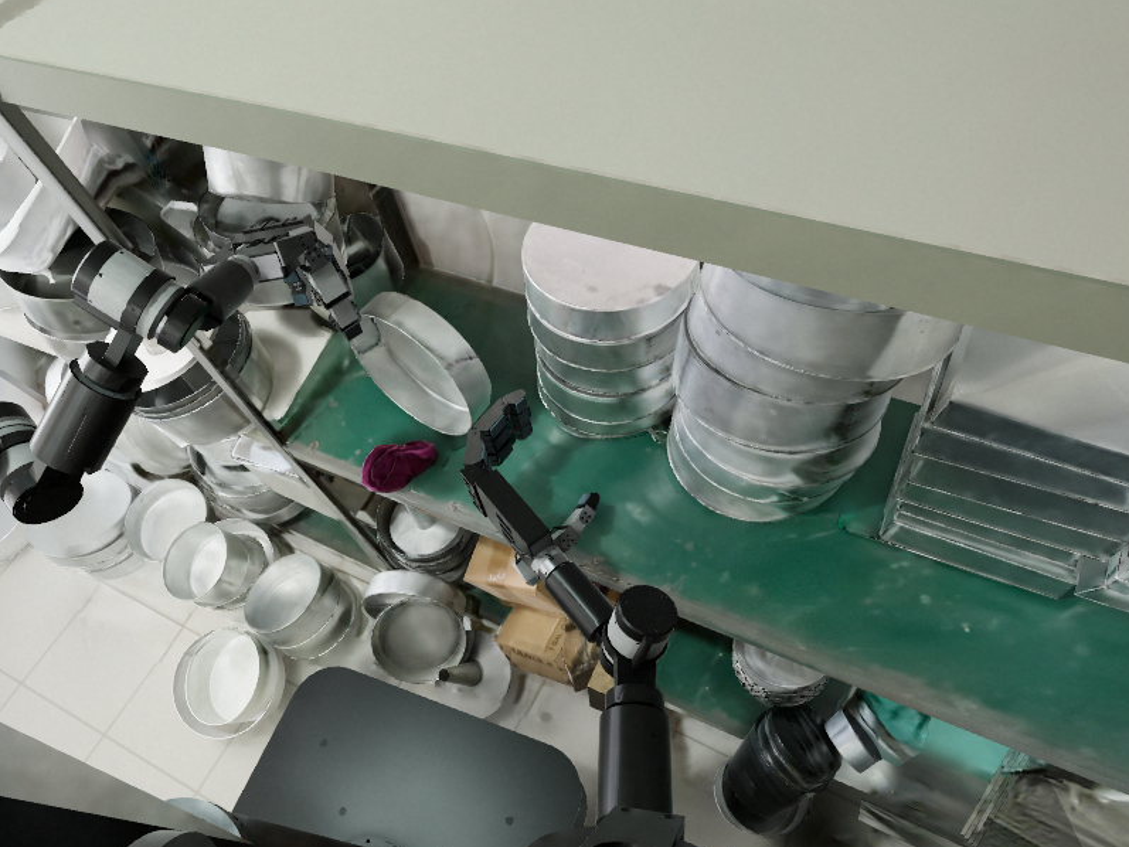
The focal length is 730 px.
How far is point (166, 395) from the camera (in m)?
1.257
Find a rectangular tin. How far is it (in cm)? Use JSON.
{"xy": [973, 490], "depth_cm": 86.1}
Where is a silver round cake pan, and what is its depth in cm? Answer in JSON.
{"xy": [404, 344], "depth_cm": 116.1}
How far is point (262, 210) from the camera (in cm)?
117.6
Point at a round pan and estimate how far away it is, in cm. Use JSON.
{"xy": [714, 400], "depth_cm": 89.3}
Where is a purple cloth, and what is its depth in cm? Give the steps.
Pixel: (394, 473)
Edge pixels: (361, 471), (436, 462)
Size in pixels = √((436 - 361)² + (471 - 462)²) = 76 px
Actual size ≈ 11.9 cm
Distance from the camera = focal length · actual size / size in pixels = 730 · 11.9 / 76 = 114.3 cm
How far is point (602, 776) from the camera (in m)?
0.702
